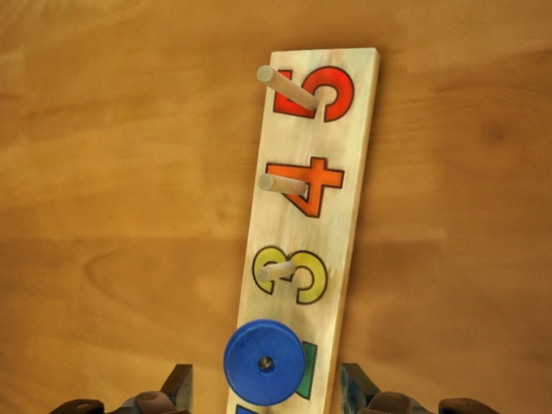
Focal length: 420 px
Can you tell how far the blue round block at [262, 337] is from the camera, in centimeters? 19.1cm.
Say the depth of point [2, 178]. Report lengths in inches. 13.2in.
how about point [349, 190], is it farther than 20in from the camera No.
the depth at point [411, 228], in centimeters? 19.6cm.
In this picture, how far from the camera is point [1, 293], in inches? 13.3in.
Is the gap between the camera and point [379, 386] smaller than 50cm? Yes.
